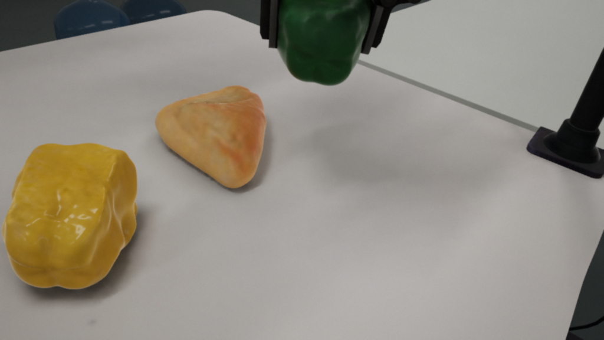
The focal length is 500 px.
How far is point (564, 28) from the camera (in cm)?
117.6
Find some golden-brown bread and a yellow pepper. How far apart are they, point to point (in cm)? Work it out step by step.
Golden-brown bread: at (228, 114), depth ~ 41.7 cm
Yellow pepper: at (76, 191), depth ~ 28.7 cm
Offset in the image plane ~ 9.0 cm
Depth offset = 41.7 - 28.7 = 13.0 cm
Total distance = sqrt(offset in the image plane**2 + depth offset**2) = sqrt(9.0**2 + 13.0**2) = 15.8 cm
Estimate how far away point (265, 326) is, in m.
0.289
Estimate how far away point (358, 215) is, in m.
0.387
